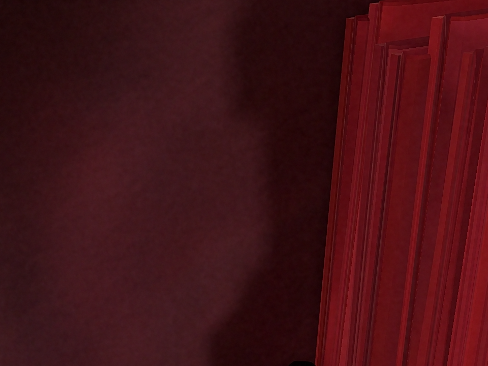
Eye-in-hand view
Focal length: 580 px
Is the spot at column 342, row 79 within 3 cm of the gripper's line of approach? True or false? False
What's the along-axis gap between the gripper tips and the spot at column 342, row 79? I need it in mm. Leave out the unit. 5
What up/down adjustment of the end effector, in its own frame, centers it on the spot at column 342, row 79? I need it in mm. up: 59
